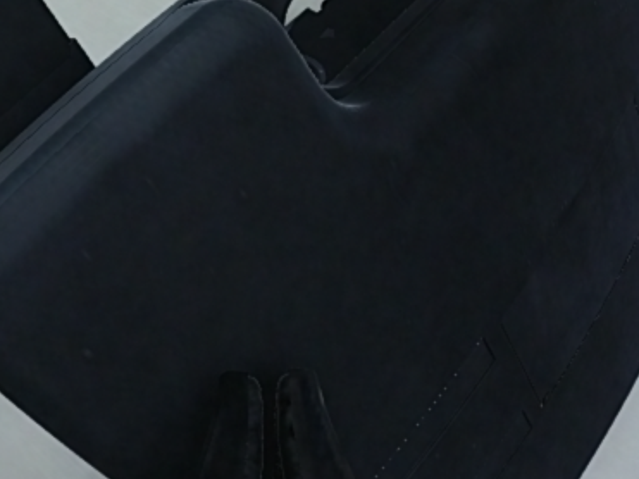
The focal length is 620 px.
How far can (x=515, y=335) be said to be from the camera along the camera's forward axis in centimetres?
16.0

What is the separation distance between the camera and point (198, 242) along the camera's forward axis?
0.329 feet

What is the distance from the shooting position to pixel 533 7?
0.145 metres

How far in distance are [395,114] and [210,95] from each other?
0.145ft

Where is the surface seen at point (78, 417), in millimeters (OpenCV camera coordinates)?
(-38, 30, 92)

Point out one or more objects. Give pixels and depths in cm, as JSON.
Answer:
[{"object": "black case", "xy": [414, 199], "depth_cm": 12.8}]

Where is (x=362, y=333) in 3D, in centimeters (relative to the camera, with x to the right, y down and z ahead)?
(0.9, 1.9, 12.6)

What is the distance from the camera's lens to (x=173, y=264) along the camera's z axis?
0.322ft

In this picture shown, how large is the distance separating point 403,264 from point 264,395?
0.131 ft

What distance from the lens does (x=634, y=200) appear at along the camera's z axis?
19.5cm

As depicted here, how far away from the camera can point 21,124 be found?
4.11 inches

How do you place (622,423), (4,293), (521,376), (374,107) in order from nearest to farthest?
(4,293) → (374,107) → (521,376) → (622,423)

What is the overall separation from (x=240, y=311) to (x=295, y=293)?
1.2 cm

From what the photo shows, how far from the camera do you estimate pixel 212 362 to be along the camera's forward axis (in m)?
0.106

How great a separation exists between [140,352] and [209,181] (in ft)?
0.100

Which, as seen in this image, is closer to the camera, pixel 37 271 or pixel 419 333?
pixel 37 271

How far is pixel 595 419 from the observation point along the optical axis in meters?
0.203
